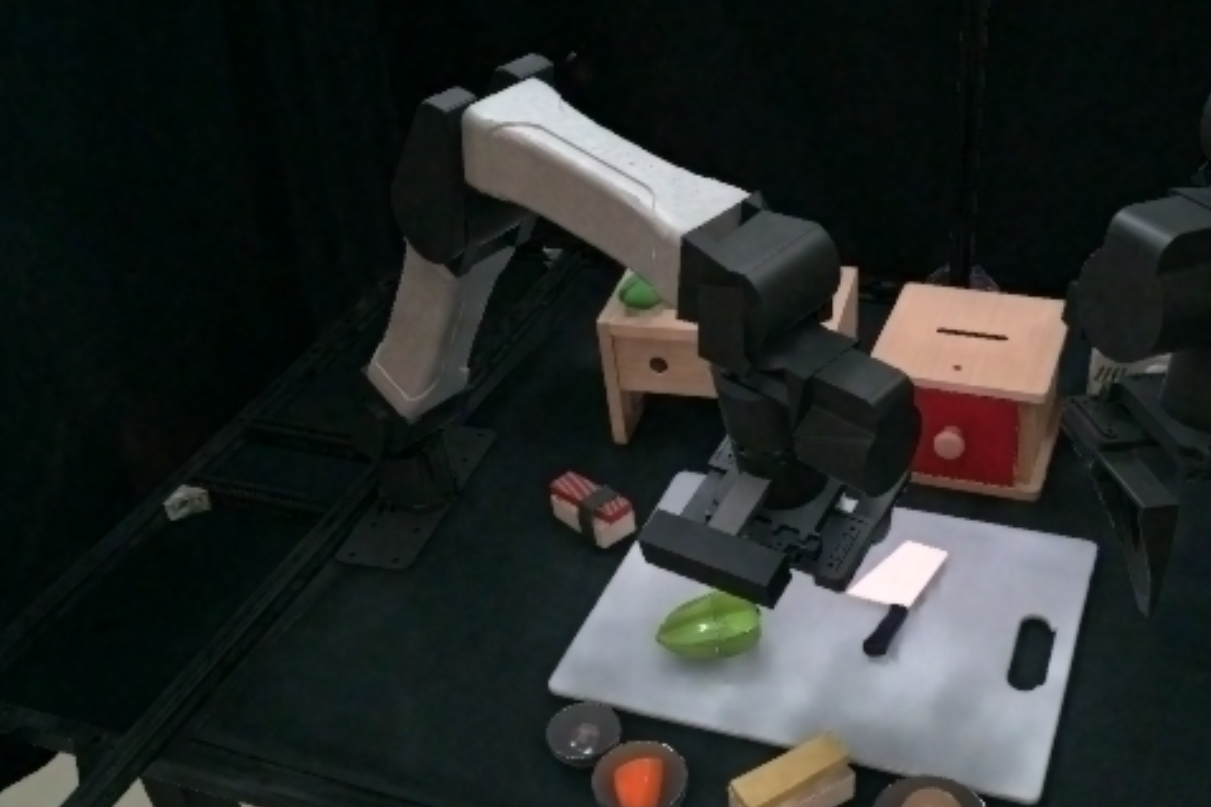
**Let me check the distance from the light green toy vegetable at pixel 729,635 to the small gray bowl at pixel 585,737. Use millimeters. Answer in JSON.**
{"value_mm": 126}

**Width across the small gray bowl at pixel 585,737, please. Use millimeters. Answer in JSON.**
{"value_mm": 50}

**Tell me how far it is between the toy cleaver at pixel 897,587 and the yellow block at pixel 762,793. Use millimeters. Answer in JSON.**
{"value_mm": 240}

